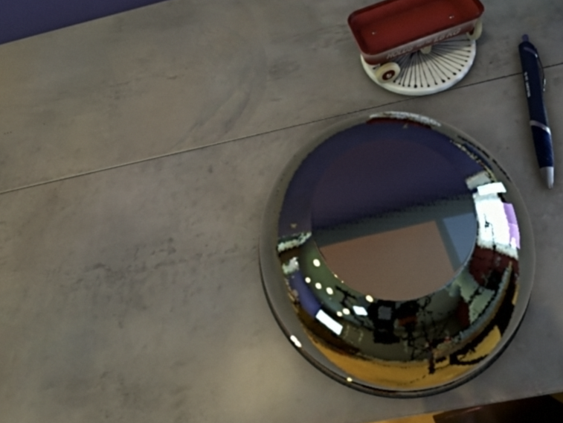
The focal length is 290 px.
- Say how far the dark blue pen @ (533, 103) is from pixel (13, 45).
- about 59.8 centimeters
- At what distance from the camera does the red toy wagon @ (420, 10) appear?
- about 20.4 centimeters
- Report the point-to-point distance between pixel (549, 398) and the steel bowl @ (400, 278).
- about 82.0 centimeters
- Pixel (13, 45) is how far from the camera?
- about 41.8 centimeters
